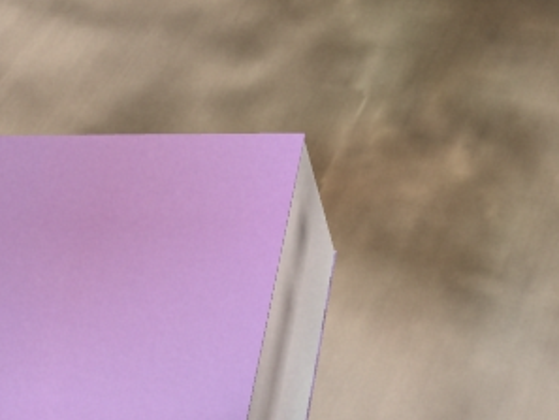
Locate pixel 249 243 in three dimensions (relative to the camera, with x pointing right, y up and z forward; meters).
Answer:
(-0.005, -0.005, 0.180)

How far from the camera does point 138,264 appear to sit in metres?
0.18

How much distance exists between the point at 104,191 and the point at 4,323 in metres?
0.03

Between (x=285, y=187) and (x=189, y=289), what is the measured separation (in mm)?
23

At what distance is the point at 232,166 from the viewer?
7.50 inches

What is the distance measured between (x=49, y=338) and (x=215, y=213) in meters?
0.03

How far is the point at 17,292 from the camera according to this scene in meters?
0.18

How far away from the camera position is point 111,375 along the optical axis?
172 mm

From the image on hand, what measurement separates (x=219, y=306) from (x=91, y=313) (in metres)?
0.02

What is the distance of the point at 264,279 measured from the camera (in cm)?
17.5

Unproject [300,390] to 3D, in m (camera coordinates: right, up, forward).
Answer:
(0.003, -0.030, 0.191)

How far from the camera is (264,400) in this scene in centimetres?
17.1

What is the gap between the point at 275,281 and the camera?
17.7cm

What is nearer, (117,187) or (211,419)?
(211,419)

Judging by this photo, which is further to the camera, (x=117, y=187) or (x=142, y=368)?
(x=117, y=187)

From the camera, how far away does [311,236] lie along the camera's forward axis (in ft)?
0.65

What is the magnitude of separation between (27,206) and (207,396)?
0.167 feet

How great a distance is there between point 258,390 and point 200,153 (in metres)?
0.04

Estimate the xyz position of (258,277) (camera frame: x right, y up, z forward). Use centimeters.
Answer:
(-0.3, -1.0, 17.6)

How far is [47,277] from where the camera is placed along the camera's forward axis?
0.18 m
